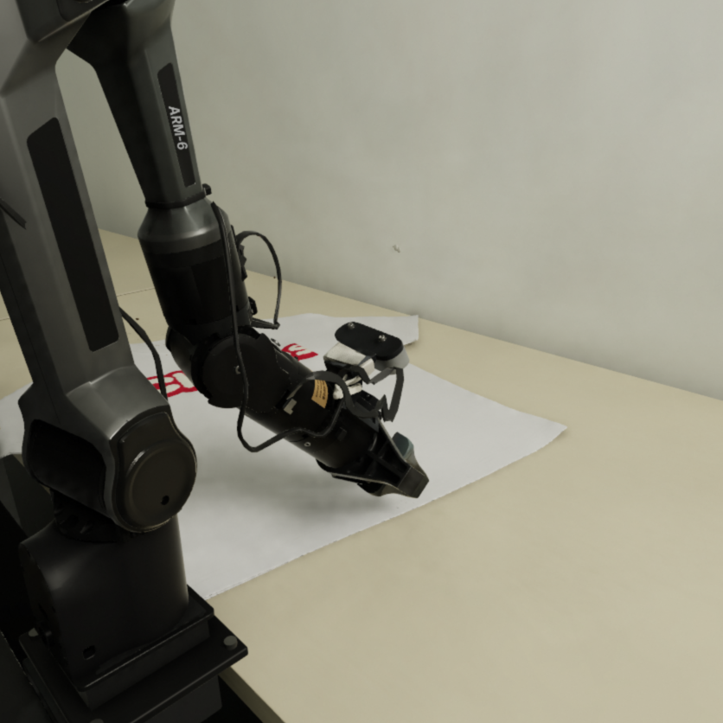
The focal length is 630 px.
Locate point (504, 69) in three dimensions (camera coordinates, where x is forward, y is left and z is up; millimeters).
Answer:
(936, -208, 422)

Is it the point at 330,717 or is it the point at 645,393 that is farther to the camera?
the point at 645,393

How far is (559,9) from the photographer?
85.6 cm

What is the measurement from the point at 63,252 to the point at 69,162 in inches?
1.71

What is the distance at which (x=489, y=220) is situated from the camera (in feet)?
3.35

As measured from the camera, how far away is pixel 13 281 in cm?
32.0

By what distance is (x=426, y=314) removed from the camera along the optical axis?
1.17 metres

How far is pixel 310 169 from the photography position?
1300 millimetres

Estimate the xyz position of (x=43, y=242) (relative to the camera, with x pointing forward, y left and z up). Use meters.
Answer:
(0.312, 0.155, 0.058)

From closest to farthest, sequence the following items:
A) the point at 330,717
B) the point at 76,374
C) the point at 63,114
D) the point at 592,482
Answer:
the point at 63,114
the point at 76,374
the point at 330,717
the point at 592,482

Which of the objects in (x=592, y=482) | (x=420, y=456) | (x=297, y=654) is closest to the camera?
(x=297, y=654)

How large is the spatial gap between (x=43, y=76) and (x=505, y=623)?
17.74 inches

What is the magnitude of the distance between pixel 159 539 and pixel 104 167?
188.3cm

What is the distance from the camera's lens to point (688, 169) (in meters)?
0.79

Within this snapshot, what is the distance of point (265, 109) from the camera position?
135.6cm

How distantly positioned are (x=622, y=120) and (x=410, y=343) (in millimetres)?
441

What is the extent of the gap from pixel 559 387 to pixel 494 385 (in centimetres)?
8.9

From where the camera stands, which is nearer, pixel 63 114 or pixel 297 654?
pixel 63 114

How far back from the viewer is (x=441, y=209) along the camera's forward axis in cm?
108.5

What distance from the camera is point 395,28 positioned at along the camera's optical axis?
1.06m

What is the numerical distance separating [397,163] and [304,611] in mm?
848

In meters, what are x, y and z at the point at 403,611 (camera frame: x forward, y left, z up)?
(0.484, -0.033, -0.194)

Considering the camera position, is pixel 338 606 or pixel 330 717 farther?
pixel 338 606
